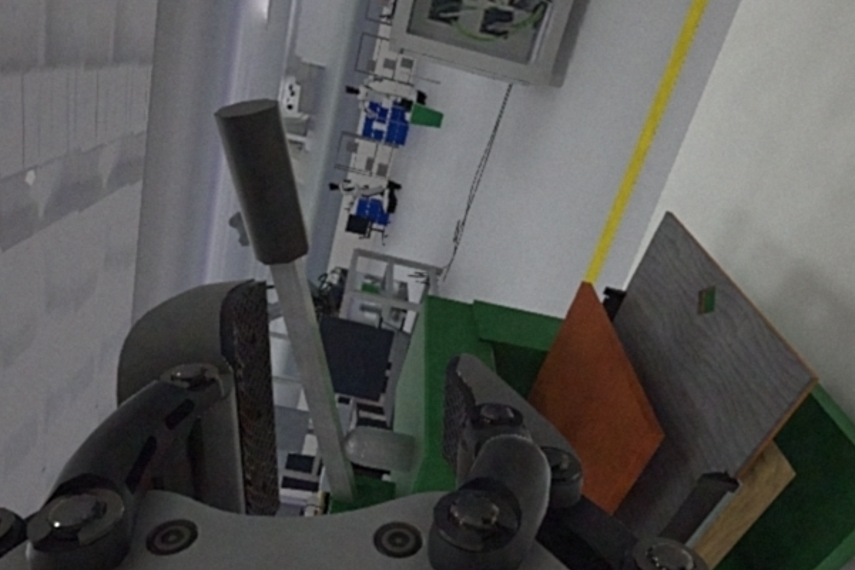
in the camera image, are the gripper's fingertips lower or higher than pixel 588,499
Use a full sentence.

The gripper's fingertips are higher in the camera image.

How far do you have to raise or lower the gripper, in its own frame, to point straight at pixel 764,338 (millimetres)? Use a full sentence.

For the arm to point straight at pixel 764,338, its up/down shift in the end effector's frame is 18 mm down.

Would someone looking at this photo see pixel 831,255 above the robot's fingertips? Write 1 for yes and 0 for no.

1.

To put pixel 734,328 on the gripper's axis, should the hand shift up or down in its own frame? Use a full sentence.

For pointing at pixel 734,328, the required vertical shift in the gripper's own frame is down.

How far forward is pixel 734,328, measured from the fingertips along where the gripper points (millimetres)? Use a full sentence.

The approach-axis offset between the TCP and pixel 734,328 is 86 mm.

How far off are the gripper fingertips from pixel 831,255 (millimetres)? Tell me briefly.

Distance from the fingertips to pixel 831,255: 279 mm.

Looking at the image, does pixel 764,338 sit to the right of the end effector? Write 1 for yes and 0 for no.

1

